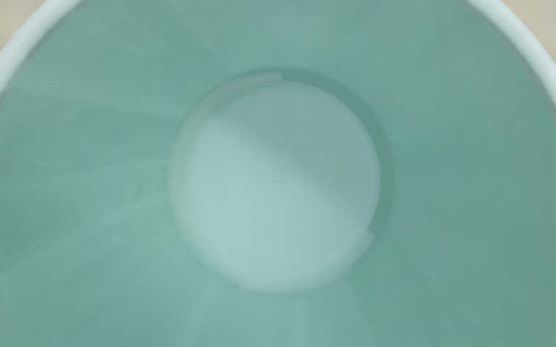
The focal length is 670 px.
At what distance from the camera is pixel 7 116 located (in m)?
0.082

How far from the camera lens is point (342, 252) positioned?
18.0 centimetres

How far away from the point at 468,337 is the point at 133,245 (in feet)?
0.235

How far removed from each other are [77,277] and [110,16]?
0.153 feet

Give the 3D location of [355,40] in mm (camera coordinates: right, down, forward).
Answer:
(14, -24, 121)

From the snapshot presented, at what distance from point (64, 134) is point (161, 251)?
6.0cm

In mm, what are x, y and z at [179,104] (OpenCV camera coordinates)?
(-23, -16, 159)

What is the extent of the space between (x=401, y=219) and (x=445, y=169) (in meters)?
0.036

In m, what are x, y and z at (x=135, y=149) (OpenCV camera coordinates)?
(-0.030, -0.005, 0.142)

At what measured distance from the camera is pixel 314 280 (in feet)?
0.586

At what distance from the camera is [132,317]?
12.3cm

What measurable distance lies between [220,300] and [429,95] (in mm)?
74

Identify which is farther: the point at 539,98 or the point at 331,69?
the point at 331,69

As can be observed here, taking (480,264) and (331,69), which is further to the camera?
(331,69)

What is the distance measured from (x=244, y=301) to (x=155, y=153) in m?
0.043

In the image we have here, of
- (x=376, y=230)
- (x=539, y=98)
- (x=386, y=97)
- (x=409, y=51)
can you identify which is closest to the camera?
(x=539, y=98)

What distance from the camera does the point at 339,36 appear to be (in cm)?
12.3

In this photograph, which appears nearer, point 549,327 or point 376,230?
point 549,327

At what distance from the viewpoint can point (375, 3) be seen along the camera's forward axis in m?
0.094

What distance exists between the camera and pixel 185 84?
0.149m

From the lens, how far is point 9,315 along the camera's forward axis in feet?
0.289

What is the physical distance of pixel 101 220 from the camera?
0.127 m

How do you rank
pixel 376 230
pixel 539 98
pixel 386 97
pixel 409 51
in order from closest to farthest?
pixel 539 98, pixel 409 51, pixel 386 97, pixel 376 230
